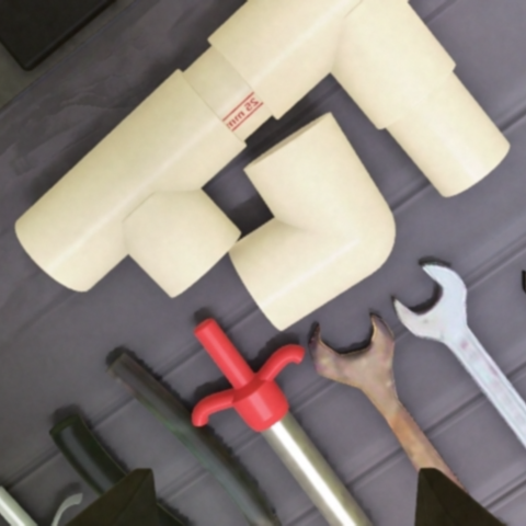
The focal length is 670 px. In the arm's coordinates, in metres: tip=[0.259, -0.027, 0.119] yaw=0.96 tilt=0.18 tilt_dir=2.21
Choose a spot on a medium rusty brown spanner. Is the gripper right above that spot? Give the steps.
Medium rusty brown spanner: at (345, 368)
Going straight down, the gripper lands at: (269, 292)
Offset right in the picture ≈ 0.032 m
Offset up in the picture ≈ -0.042 m
Picture right, in the arm's axes = (cos(yaw), sin(yaw)) = (cos(0.96), sin(0.96)) = (0.574, 0.819)
Picture up, in the arm's axes = (-sin(yaw), cos(yaw)) = (-0.819, 0.574)
Move = offset right * picture right + offset up * picture up = 0.032 * (0.574, 0.819) + (-0.042) * (-0.819, 0.574) = (0.053, 0.002) m
New position = tip + move = (0.259, -0.027) + (0.053, 0.002) = (0.312, -0.025) m
Distance to move = sqrt(0.053^2 + 0.002^2) = 0.053 m
Lined up (within 0.02 m)? 0.053 >= 0.02, so no
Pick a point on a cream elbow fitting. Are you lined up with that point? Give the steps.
Cream elbow fitting: at (357, 228)
Going straight down, the gripper lands at: (269, 292)
Offset right in the picture ≈ 0.032 m
Offset up in the picture ≈ 0.022 m
Picture right, in the arm's axes = (cos(yaw), sin(yaw)) = (cos(0.96), sin(0.96)) = (0.574, 0.819)
Picture up, in the arm's axes = (-sin(yaw), cos(yaw)) = (-0.819, 0.574)
Move = offset right * picture right + offset up * picture up = 0.032 * (0.574, 0.819) + 0.022 * (-0.819, 0.574) = (0.000, 0.039) m
New position = tip + move = (0.259, -0.027) + (0.000, 0.039) = (0.259, 0.012) m
Distance to move = sqrt(0.000^2 + 0.039^2) = 0.039 m
Lined up (within 0.02 m)? 0.039 >= 0.02, so no
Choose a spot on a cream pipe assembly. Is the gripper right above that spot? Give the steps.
Cream pipe assembly: at (374, 45)
Going straight down, the gripper lands at: (269, 292)
Offset right in the picture ≈ 0.038 m
Offset up in the picture ≈ 0.085 m
Picture right, in the arm's axes = (cos(yaw), sin(yaw)) = (cos(0.96), sin(0.96)) = (0.574, 0.819)
Picture up, in the arm's axes = (-sin(yaw), cos(yaw)) = (-0.819, 0.574)
Move = offset right * picture right + offset up * picture up = 0.038 * (0.574, 0.819) + 0.085 * (-0.819, 0.574) = (-0.048, 0.080) m
New position = tip + move = (0.259, -0.027) + (-0.048, 0.080) = (0.211, 0.053) m
Distance to move = sqrt((-0.048)^2 + 0.080^2) = 0.093 m
Lined up (within 0.02 m)? 0.093 >= 0.02, so no
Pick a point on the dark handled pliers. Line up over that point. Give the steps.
Dark handled pliers: at (153, 402)
Going straight down, the gripper lands at: (269, 292)
Offset right in the picture ≈ -0.048 m
Offset up in the picture ≈ -0.053 m
Picture right, in the arm's axes = (cos(yaw), sin(yaw)) = (cos(0.96), sin(0.96)) = (0.574, 0.819)
Picture up, in the arm's axes = (-sin(yaw), cos(yaw)) = (-0.819, 0.574)
Move = offset right * picture right + offset up * picture up = -0.048 * (0.574, 0.819) + (-0.053) * (-0.819, 0.574) = (0.016, -0.070) m
New position = tip + move = (0.259, -0.027) + (0.016, -0.070) = (0.275, -0.097) m
Distance to move = sqrt(0.016^2 + (-0.070)^2) = 0.072 m
Already lined up (within 0.02 m)? 0.072 >= 0.02, so no
